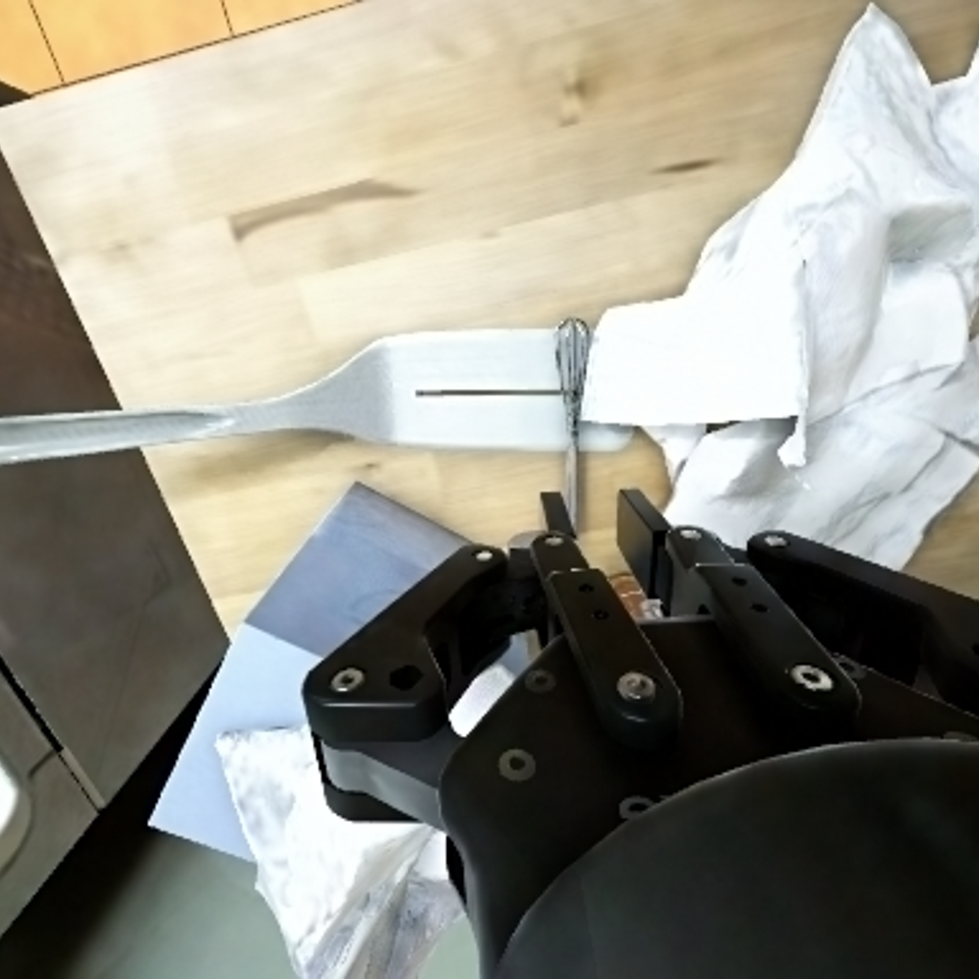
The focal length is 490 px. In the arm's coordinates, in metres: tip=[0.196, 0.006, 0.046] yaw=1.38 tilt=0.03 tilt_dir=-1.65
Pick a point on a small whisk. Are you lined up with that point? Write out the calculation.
Small whisk: at (569, 493)
Spot straight below the gripper: (556, 440)
Offset right in the image ≈ 0.006 m
Offset up in the image ≈ -0.028 m
Image right, in the arm's axes = (cos(yaw), sin(yaw)) = (cos(1.38), sin(1.38)) = (0.190, 0.982)
Image up, in the arm's axes = (-sin(yaw), cos(yaw)) = (-0.982, 0.190)
Move = offset right × image right + offset up × image up = 0.006 × (0.190, 0.982) + (-0.028) × (-0.982, 0.190) = (0.029, 0.001) m
Target = tip + move = (0.196, 0.006) + (0.029, 0.001) = (0.225, 0.007) m
Length of the move = √(0.029² + 0.001²) = 0.029 m
Lined up (within 0.02 m)? 0.029 ≥ 0.02, so no
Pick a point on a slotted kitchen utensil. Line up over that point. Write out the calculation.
Slotted kitchen utensil: at (368, 383)
Spot straight below the gripper: (556, 440)
Offset right in the image ≈ -0.098 m
Offset up in the image ≈ 0.036 m
Image right, in the arm's axes = (cos(yaw), sin(yaw)) = (cos(1.38), sin(1.38)) = (0.190, 0.982)
Image up, in the arm's axes = (-sin(yaw), cos(yaw)) = (-0.982, 0.190)
Move = offset right × image right + offset up × image up = -0.098 × (0.190, 0.982) + 0.036 × (-0.982, 0.190) = (-0.054, -0.089) m
Target = tip + move = (0.196, 0.006) + (-0.054, -0.089) = (0.142, -0.083) m
Length of the move = √((-0.054)² + (-0.089)²) = 0.104 m
Already lined up (within 0.02 m)? 0.104 ≥ 0.02, so no
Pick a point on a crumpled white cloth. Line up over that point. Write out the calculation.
Crumpled white cloth: at (791, 348)
Spot straight below the gripper: (556, 440)
Offset right in the image ≈ 0.083 m
Offset up in the image ≈ 0.051 m
Image right, in the arm's axes = (cos(yaw), sin(yaw)) = (cos(1.38), sin(1.38)) = (0.190, 0.982)
Image up, in the arm's axes = (-sin(yaw), cos(yaw)) = (-0.982, 0.190)
Move = offset right × image right + offset up × image up = 0.083 × (0.190, 0.982) + 0.051 × (-0.982, 0.190) = (-0.034, 0.091) m
Target = tip + move = (0.196, 0.006) + (-0.034, 0.091) = (0.162, 0.097) m
Length of the move = √((-0.034)² + 0.091²) = 0.097 m
Already lined up (within 0.02 m)? 0.097 ≥ 0.02, so no
